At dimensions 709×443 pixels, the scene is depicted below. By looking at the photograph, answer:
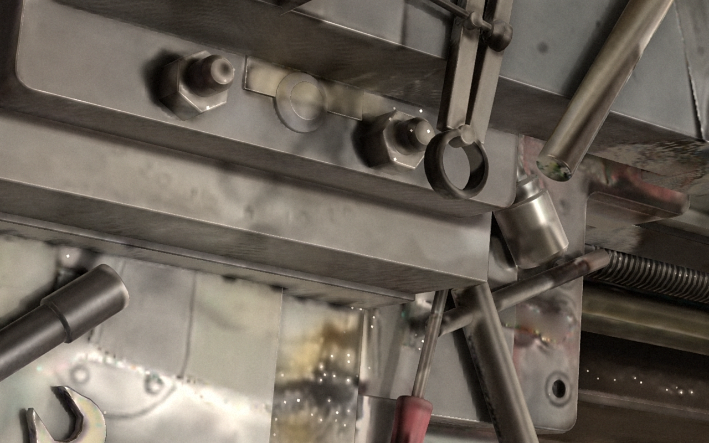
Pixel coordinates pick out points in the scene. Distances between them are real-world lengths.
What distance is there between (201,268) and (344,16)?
0.162 m

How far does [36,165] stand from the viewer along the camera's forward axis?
0.497m

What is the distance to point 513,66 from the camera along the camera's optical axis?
1.716 feet

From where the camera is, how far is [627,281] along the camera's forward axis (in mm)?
1062

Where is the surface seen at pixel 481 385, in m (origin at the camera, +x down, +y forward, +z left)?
(0.080, 0.716, -0.062)

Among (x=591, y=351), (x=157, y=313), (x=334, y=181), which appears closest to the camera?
(x=334, y=181)

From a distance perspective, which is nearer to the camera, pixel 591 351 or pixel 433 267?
pixel 433 267

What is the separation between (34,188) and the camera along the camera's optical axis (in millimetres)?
498

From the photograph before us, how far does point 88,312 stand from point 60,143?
84 millimetres

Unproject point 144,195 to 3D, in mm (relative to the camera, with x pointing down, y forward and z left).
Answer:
(-9, 519, 74)

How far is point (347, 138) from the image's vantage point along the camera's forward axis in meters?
0.539

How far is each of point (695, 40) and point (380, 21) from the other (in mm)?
155

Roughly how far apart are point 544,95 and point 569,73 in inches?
0.52

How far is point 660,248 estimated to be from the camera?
0.999m

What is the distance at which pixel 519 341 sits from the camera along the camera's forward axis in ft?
2.491

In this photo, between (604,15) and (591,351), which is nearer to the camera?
(604,15)

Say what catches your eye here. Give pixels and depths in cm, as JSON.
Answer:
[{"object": "silver combination spanner", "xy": [84, 412], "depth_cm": 56.8}, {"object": "red handled screwdriver", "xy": [406, 408], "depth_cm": 66.7}, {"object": "steel spring caliper", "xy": [482, 66], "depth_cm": 50.6}]

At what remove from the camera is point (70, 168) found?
504 mm
